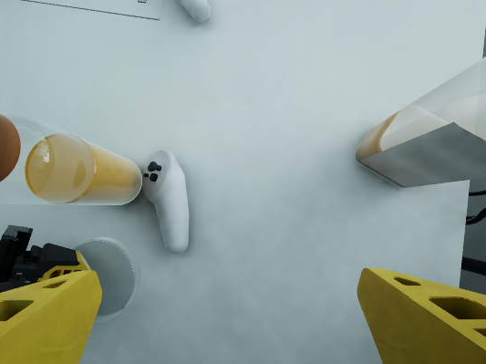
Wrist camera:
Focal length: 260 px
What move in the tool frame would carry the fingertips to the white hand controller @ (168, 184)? Left: 6.7 centimeters, down: 6.0 centimeters, forward: 20.0 centimeters
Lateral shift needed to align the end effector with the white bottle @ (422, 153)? Right: 18.3 centimeters
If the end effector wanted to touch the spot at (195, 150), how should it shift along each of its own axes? Left: 4.1 centimeters, down: 4.3 centimeters, forward: 26.9 centimeters
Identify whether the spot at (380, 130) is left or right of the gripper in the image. Right
